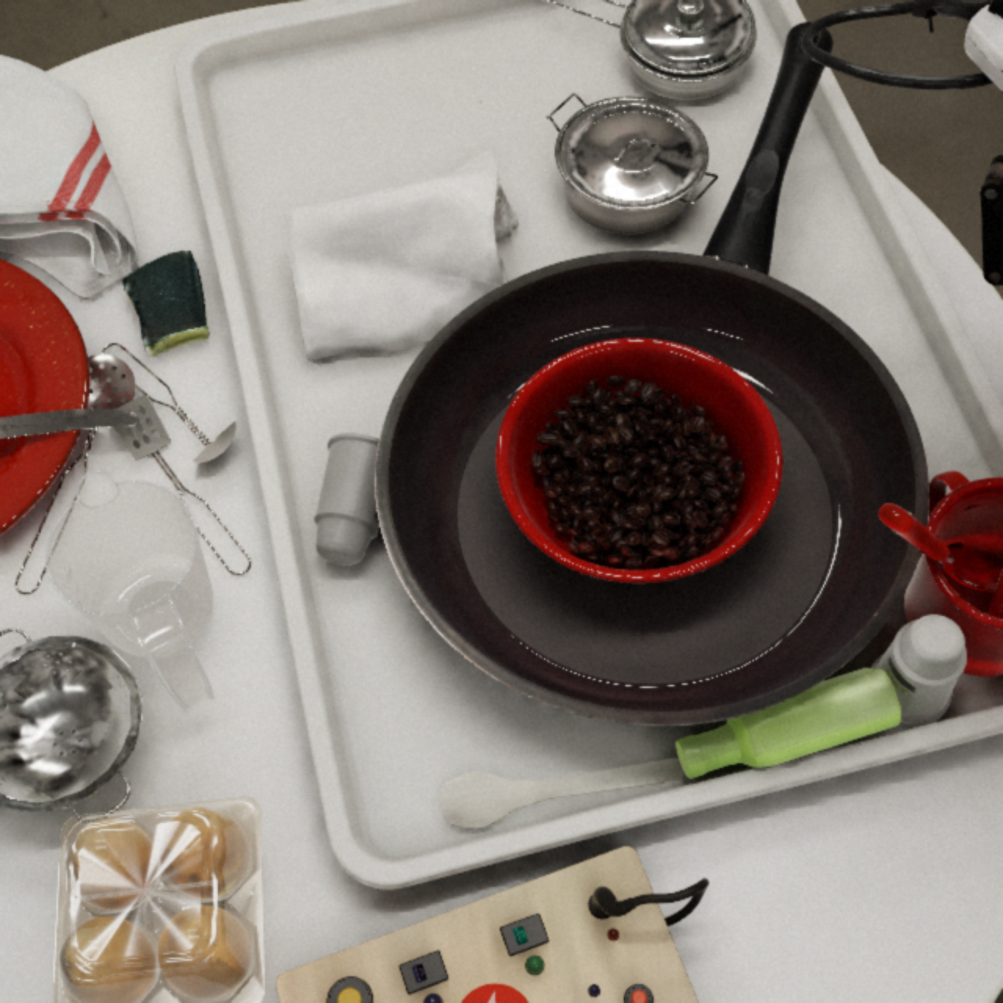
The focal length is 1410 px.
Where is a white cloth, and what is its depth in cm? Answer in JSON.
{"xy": [387, 264], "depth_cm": 91.5}
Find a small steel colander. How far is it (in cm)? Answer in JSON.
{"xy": [60, 779], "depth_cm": 78.1}
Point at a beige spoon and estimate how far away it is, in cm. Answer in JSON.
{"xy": [475, 798], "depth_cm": 76.9}
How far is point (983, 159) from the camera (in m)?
1.946
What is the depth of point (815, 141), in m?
0.996
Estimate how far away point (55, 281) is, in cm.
96.4
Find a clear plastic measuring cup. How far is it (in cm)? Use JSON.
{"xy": [99, 569], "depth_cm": 82.4}
